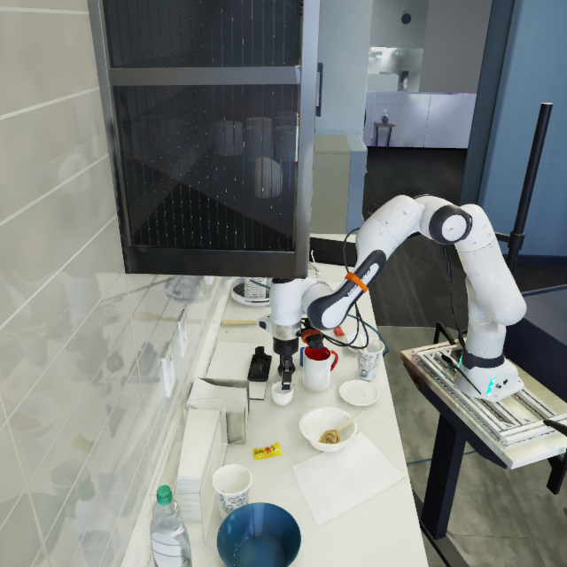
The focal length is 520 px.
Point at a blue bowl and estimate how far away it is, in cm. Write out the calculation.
Location: (265, 539)
Edges: (217, 534), (300, 534)
Size in the image = 300 - 217 = 83 px
Real size: about 17.5 cm
Distance from the camera = focal length * real size / size in the image = 520 * 17.5 / 83 = 109.6 cm
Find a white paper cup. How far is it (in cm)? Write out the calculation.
Location: (236, 488)
Edges: (227, 465), (239, 507)
Size in the image = sqrt((239 - 227)^2 + (507 - 465)^2) = 44 px
Real size: about 9.5 cm
Distance from the camera = focal length * real size / size in the image = 520 * 9.5 / 44 = 112.3 cm
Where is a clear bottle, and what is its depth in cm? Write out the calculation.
Location: (164, 547)
Edges: (150, 536), (187, 531)
Size in the image = sqrt((187 - 150)^2 + (536 - 531)^2) = 37 px
Real size: about 7.5 cm
Distance from the camera = focal length * real size / size in the image = 520 * 7.5 / 37 = 105.4 cm
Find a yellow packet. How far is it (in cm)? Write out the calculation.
Location: (262, 454)
Edges: (253, 456), (279, 448)
Size in the image = sqrt((279 - 253)^2 + (456 - 448)^2) = 27 px
Real size: about 7.4 cm
Distance from the camera = focal length * real size / size in the image = 520 * 7.4 / 27 = 142.5 cm
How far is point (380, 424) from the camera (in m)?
1.480
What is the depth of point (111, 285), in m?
0.882
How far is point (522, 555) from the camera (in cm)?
206.8
